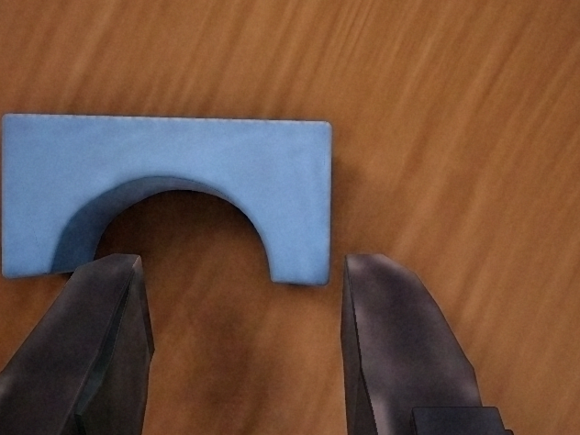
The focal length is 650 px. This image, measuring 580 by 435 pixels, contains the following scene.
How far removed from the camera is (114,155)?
12.1 cm

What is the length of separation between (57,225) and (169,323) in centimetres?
4.0

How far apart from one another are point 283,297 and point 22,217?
0.193ft

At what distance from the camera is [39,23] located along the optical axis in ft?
0.49

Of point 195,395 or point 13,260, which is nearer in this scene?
point 13,260

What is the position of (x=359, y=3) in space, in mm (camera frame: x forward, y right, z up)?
(149, 16, 49)

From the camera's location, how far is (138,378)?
11.2cm

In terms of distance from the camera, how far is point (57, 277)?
150 mm

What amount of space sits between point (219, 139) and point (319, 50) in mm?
43

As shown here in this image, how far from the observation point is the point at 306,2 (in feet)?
0.49

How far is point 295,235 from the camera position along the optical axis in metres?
0.12

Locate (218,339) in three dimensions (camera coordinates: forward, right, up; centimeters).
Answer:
(14.9, -1.6, -2.8)

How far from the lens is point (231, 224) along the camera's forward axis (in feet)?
0.49

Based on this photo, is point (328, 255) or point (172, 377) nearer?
point (328, 255)

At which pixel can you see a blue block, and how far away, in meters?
(54,194), 0.121 meters

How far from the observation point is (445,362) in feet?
0.31

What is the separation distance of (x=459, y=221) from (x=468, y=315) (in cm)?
2.1
